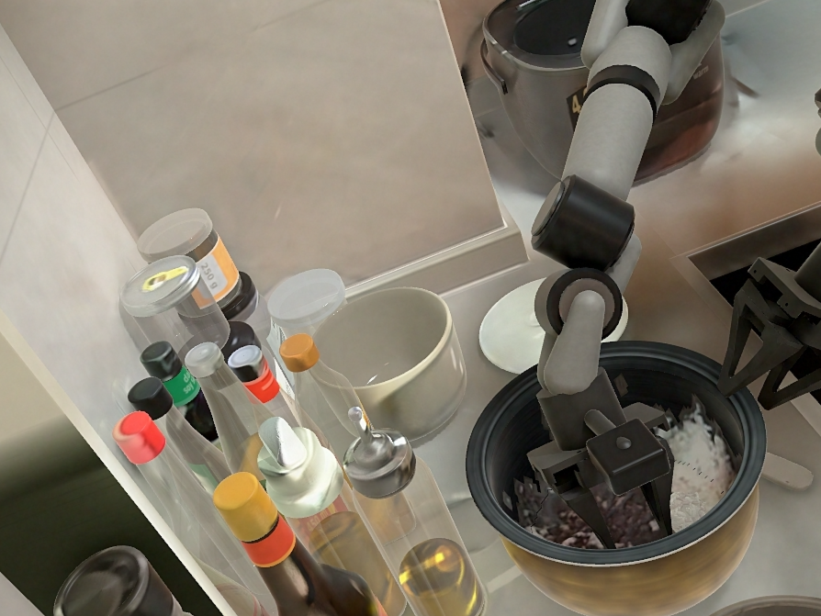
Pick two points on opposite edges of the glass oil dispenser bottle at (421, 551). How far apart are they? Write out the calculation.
Physical size ≈ 6.4 cm
Edge pixels: (389, 568), (458, 532)
Size in the image = sqrt((458 - 389)^2 + (568 - 532)^2) = 78 px
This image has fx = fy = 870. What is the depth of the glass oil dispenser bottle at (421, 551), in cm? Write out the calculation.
Distance = focal length * physical size / size in the image = 870 * 6.4 / 78 = 71.4 cm
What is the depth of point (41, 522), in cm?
50.3
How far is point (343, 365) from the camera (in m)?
1.022
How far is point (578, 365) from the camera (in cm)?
64.0
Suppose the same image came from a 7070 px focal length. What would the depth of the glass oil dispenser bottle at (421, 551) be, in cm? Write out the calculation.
Distance = focal length * physical size / size in the image = 7070 * 6.4 / 78 = 580.1 cm
